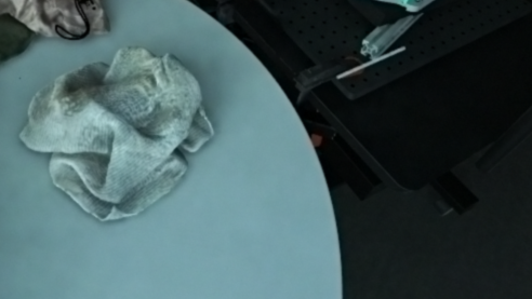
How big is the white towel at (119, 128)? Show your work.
Actual size ≈ 20.8 cm
Edge pixels: (51, 179), (192, 75)
Size in pixels = √((192 - 51)² + (179 - 75)²) = 175 px
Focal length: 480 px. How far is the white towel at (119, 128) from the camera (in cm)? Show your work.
Depth = focal length · actual size / size in pixels = 480 · 20.8 / 175 = 57.1 cm
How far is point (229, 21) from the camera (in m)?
0.800
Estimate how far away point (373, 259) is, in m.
1.360
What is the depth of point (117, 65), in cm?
61.9
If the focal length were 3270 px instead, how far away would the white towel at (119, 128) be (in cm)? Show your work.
Depth = focal length · actual size / size in pixels = 3270 · 20.8 / 175 = 388.7 cm
